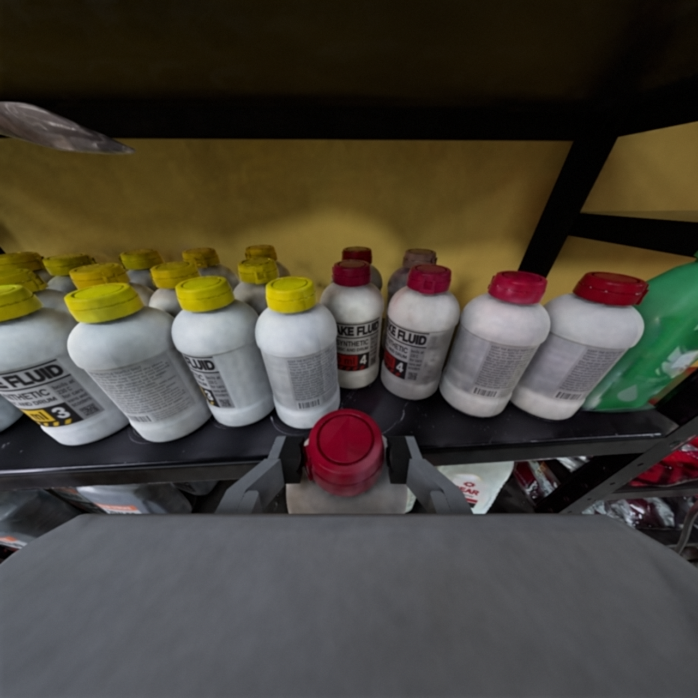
Prompt: Give me the range from the camera to the white bottle at (480, 374).
Response: Somewhere near 23.2cm.

Prompt: The point at (251, 652) and the point at (503, 81): which one is nearer to the camera?
Response: The point at (251, 652) is nearer.

Prompt: does the point at (438, 94) sit further than 40cm away from the lens
Return a boolean.
Response: false

